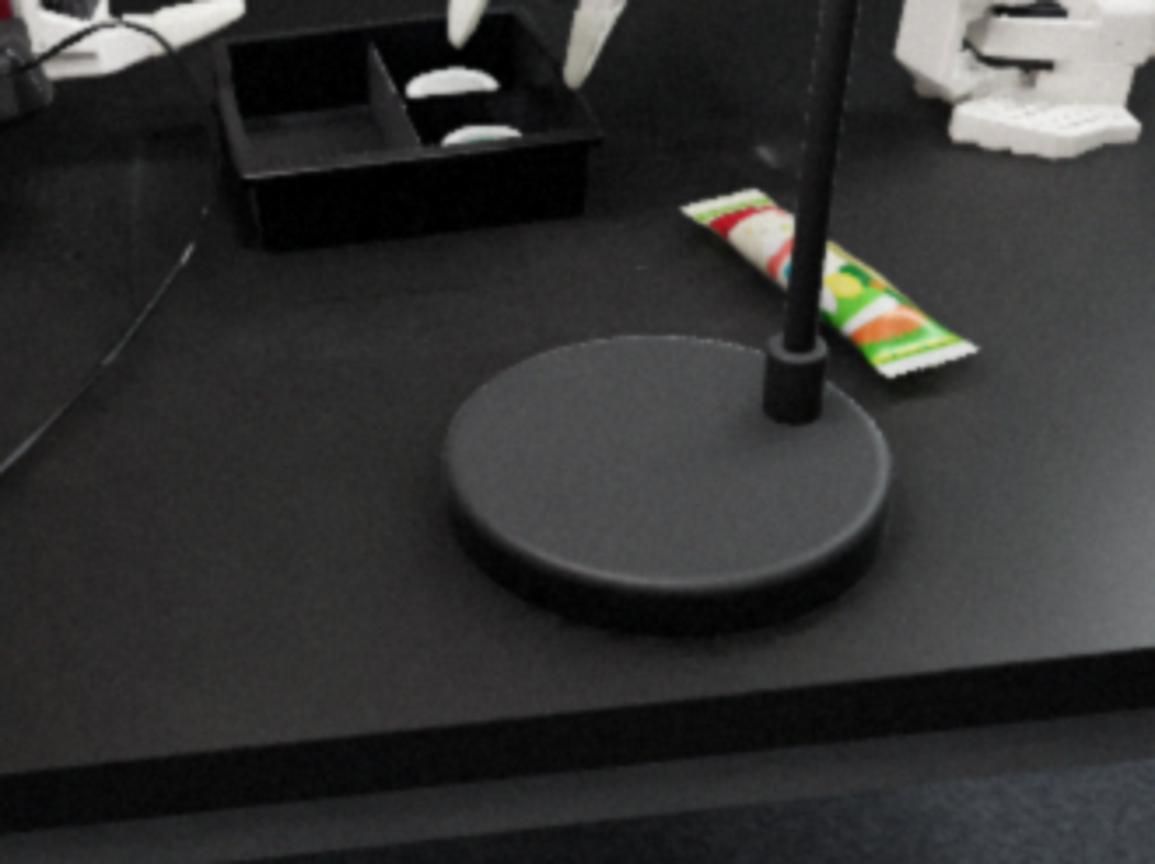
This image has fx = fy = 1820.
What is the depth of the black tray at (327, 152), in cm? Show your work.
True size ≈ 17.2 cm
Edge pixels: (227, 149), (587, 106)
Apparent size = sqrt((587 - 227)^2 + (149 - 106)^2) = 363 px
Distance from the camera = focal length * true size / apparent size = 1820 * 17.2 / 363 = 86.2 cm
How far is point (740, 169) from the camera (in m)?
0.89
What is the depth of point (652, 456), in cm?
65.2
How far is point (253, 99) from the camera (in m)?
0.97
